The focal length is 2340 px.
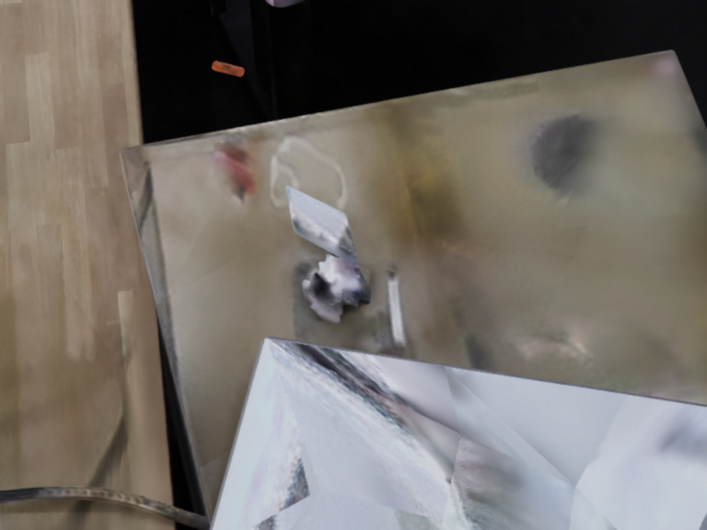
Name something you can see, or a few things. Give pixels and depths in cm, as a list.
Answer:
- crumpled paper (321, 290): 235.3 cm

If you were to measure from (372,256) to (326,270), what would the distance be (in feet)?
0.202

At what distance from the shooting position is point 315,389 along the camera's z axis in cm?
210.0

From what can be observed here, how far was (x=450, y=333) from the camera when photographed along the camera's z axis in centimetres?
235.2

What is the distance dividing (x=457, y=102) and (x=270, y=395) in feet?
1.707

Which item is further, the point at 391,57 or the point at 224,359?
the point at 391,57

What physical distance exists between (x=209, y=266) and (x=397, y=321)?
0.678 feet

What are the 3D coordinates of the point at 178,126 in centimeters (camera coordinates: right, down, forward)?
(-25.8, -20.4, 344.4)

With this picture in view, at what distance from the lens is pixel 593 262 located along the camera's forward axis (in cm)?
238.0

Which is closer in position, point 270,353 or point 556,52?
point 270,353

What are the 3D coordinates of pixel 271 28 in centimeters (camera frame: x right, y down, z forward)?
(-11.1, -32.0, 316.8)

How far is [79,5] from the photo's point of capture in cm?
266.0

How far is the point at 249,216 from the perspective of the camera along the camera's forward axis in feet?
8.007

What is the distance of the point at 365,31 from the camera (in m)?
3.522

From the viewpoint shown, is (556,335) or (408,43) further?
(408,43)

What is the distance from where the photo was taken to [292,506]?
203.5 cm

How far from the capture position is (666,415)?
2056 mm

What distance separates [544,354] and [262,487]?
40.6 cm
